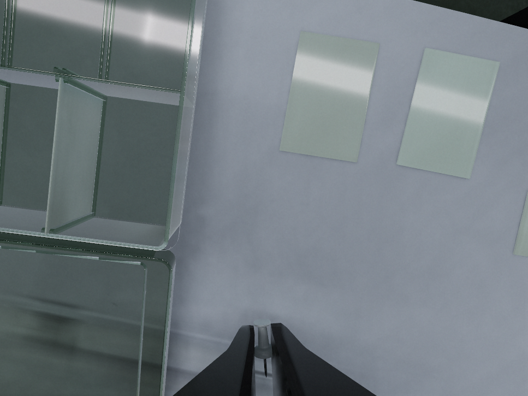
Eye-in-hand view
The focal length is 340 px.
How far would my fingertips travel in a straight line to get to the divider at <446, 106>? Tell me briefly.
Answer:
Looks like 152 mm.
